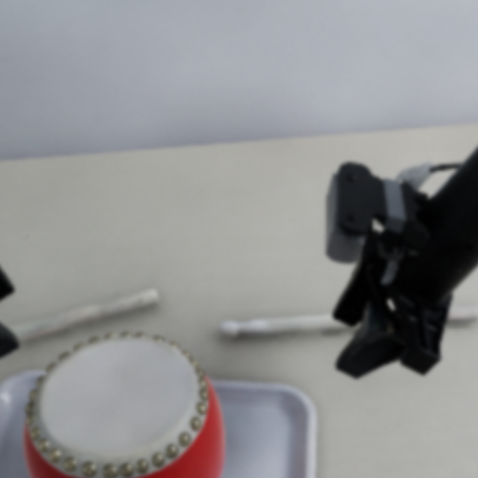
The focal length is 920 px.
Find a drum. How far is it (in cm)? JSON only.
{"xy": [93, 474], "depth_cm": 58.0}
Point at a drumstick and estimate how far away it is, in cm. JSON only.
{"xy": [287, 329], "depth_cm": 79.6}
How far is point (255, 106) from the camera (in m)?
0.98
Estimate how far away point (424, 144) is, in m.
1.01
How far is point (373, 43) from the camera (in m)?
0.95
